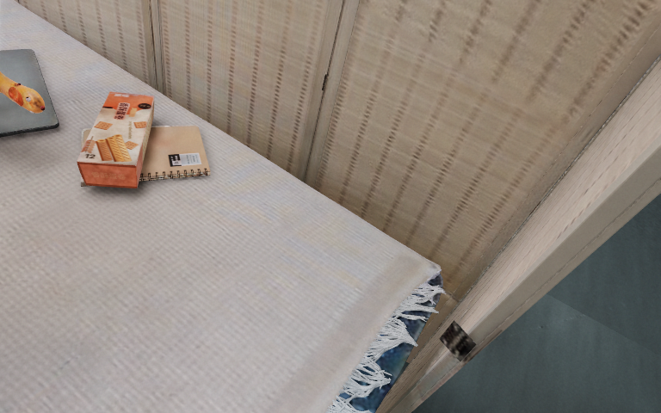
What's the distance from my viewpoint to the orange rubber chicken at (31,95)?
From the lens, the orange rubber chicken at (31,95) is about 594 mm away.
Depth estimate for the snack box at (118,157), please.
From where the picture was taken, the snack box at (118,157) is about 621 mm away.
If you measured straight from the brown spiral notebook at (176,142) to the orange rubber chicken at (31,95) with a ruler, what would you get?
The vector from the brown spiral notebook at (176,142) to the orange rubber chicken at (31,95) has a length of 226 mm.
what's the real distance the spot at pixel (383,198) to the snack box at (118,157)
The straight-line distance between the spot at pixel (383,198) and the snack box at (118,157) is 571 mm.
